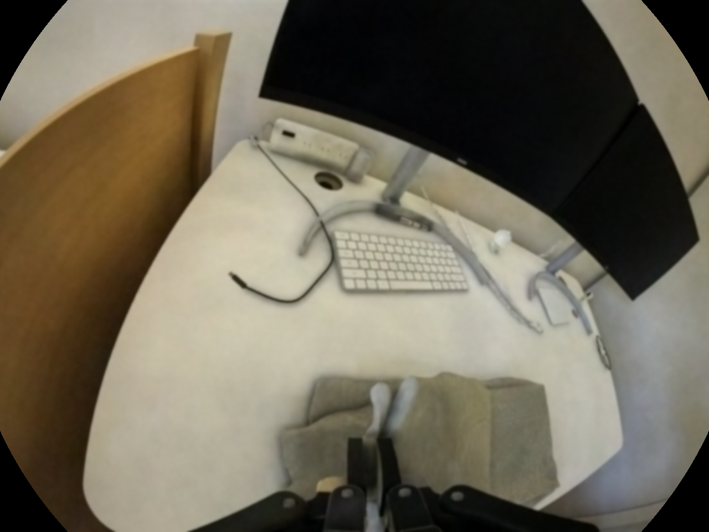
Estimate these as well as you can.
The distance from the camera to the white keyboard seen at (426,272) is 485 mm.
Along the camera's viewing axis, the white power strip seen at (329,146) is 525 mm out.
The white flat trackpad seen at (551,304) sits 637 mm from the camera.
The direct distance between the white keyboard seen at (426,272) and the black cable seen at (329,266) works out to 189 mm.
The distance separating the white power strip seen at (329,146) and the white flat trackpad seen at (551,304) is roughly 734 mm.
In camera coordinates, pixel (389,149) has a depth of 596 mm.
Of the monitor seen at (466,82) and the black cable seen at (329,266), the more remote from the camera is the black cable.
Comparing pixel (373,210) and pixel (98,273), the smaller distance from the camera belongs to pixel (98,273).
